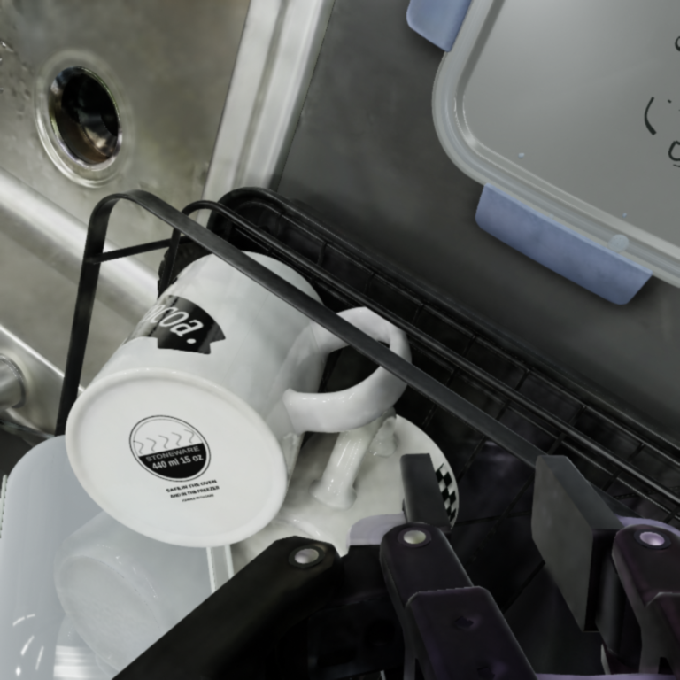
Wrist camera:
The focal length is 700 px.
I need to know: is the black dish rack seen at column 480, row 420 over 13 cm from the camera?
A) No
B) Yes
B)
Find which of the point at column 458, row 444 and the white mug seen at column 202, row 459 lies farther from the camera.
A) the point at column 458, row 444
B) the white mug seen at column 202, row 459
A)
quick check: the point at column 42, row 27 or the point at column 456, row 337 closer to cam?
A) the point at column 456, row 337
B) the point at column 42, row 27
A)
Which of the two, the point at column 551, row 559 or the point at column 248, row 300, is further from the camera?
A) the point at column 248, row 300
B) the point at column 551, row 559
A)
